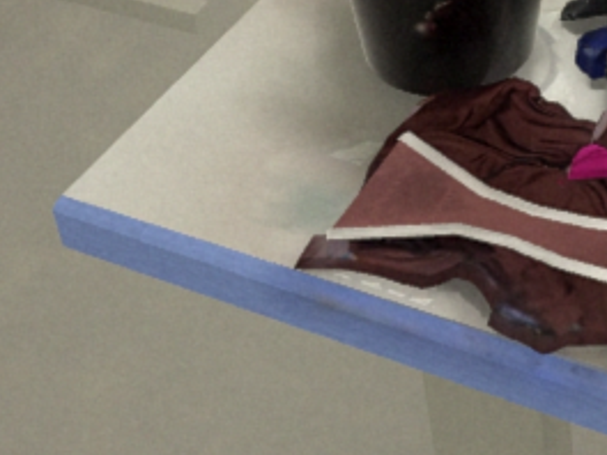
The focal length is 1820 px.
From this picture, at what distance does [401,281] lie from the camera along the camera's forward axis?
1.09 m

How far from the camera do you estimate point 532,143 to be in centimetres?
115.5

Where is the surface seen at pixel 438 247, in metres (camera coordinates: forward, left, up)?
(1.086, -0.080, -0.012)

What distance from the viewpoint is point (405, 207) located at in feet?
3.61

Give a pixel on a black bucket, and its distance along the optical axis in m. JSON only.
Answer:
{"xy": [421, 33], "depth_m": 1.174}

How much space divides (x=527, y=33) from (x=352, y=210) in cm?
19.9

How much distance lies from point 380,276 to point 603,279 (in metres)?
0.14

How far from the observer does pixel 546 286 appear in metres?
1.04

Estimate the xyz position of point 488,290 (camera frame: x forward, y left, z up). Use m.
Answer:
(1.045, -0.107, -0.036)

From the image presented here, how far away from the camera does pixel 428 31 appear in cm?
117.1

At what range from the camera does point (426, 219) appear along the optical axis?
109.1 cm

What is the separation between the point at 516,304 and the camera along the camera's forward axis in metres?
1.03

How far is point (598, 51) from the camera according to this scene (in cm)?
118.1

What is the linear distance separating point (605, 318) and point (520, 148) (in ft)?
0.56
